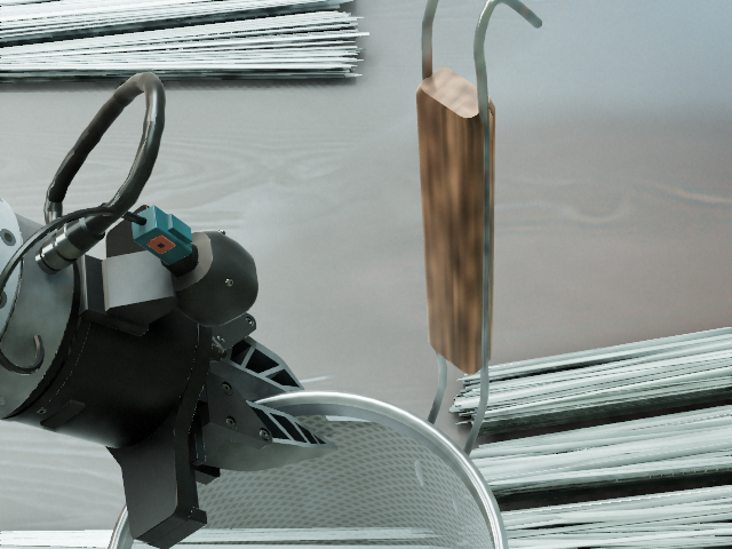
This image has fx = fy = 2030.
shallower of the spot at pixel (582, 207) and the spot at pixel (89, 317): The spot at pixel (89, 317)
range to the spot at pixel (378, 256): 1.20 meters
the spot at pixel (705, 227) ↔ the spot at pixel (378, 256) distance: 0.20 meters
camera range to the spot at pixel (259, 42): 1.30 meters
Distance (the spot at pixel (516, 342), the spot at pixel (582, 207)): 0.12 meters
